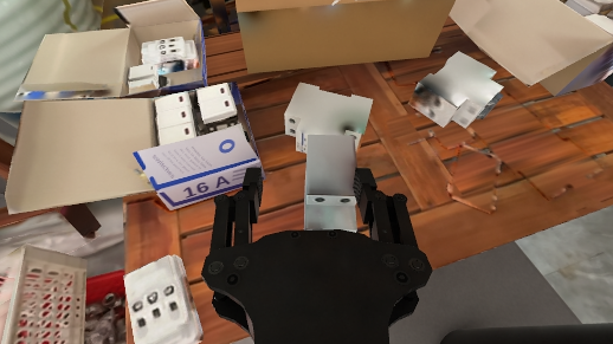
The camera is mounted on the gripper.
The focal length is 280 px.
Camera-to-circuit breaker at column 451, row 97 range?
~33.4 centimetres
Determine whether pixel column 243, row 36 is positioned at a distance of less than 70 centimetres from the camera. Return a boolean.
true
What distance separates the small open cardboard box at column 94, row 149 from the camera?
~25.6 centimetres
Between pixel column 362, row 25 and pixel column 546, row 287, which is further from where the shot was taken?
pixel column 546, row 287
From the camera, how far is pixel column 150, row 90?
~32.1 centimetres
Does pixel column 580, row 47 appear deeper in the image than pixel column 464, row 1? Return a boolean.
false
